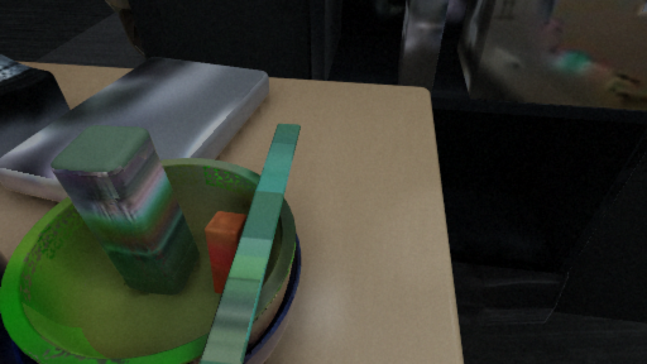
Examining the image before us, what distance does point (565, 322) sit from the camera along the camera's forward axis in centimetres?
131.0

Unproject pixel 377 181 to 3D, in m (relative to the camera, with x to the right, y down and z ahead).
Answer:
(0.046, -0.001, 0.341)

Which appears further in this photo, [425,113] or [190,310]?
[425,113]

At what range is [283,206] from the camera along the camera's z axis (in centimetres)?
23.2

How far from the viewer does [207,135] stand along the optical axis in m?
0.34

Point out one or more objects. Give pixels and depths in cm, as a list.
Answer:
- green block (129, 192): 19.0 cm
- long green strip (267, 195): 22.7 cm

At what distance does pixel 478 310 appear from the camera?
1246 millimetres

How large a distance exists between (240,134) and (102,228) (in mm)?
206

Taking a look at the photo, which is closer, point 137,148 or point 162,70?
point 137,148

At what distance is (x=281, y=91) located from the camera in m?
0.46

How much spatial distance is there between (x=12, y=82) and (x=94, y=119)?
0.07m

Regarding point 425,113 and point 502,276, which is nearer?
point 425,113

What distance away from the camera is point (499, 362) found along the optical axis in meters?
1.22

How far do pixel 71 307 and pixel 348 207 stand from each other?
7.53 inches

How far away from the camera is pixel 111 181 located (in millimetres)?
182

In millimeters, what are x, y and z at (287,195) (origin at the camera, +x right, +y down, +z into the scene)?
(-30, 11, 328)

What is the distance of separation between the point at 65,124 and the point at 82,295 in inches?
7.66

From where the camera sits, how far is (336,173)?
1.145 ft
